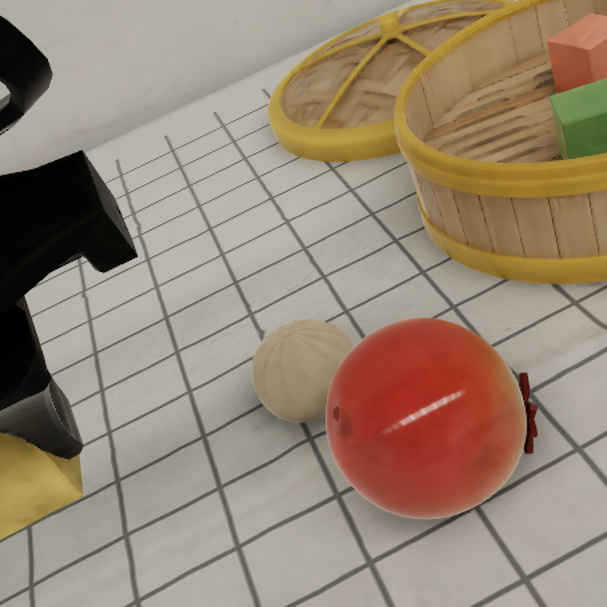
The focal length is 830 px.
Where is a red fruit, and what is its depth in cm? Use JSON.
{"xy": [400, 388], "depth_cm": 29.4}
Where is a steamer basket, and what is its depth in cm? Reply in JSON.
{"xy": [464, 148], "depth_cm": 49.2}
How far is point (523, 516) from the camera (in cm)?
32.2
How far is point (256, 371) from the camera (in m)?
0.394
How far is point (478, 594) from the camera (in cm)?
30.3
